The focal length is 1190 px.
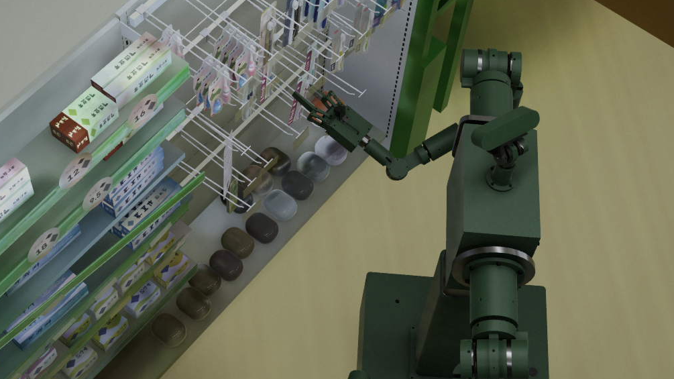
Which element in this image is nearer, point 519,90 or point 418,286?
point 519,90

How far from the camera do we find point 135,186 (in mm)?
3089

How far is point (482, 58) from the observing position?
3.014 m

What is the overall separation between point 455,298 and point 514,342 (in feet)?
1.736

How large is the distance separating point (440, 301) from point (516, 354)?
1.926ft

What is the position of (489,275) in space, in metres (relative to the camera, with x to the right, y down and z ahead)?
(0.345, 0.193, 2.683)

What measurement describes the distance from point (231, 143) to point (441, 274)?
661 mm

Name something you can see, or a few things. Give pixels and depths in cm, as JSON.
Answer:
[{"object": "display hook fixture", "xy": [243, 92], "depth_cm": 283.4}]

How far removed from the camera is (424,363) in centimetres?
350.2

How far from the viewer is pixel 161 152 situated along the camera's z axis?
3.110m

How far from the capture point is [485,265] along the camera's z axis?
8.859ft

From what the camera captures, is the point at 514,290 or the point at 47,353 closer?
the point at 514,290

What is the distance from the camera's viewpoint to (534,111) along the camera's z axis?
262.4cm

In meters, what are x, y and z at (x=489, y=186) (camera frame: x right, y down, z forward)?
(0.352, -0.006, 2.738)

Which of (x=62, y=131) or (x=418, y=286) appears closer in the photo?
(x=62, y=131)

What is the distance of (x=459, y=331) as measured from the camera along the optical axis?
3.299 metres

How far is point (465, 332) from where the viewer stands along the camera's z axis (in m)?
3.301

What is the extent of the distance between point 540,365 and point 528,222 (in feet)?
3.489
